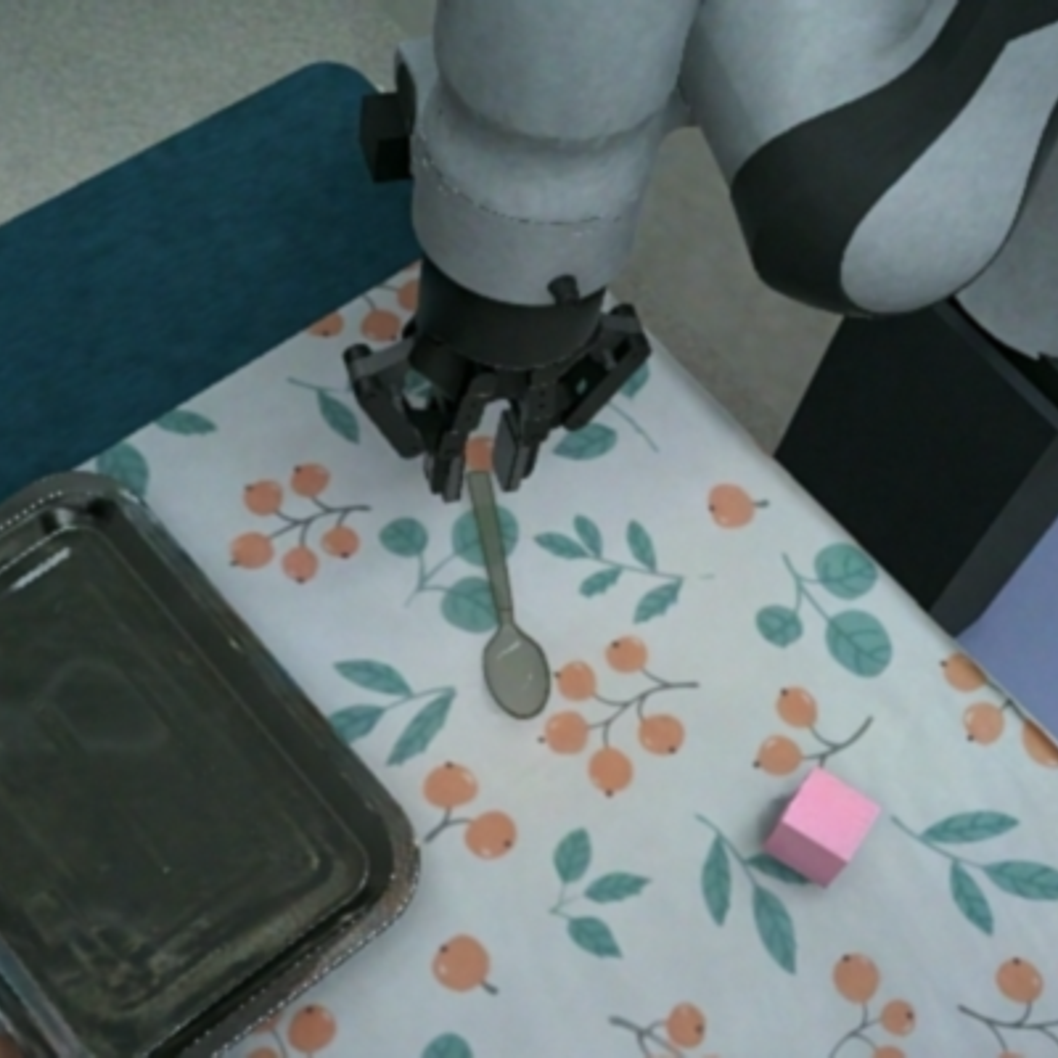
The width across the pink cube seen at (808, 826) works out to 4 cm.
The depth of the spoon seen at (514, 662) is 98 cm.
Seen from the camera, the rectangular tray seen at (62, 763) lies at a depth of 92 cm.
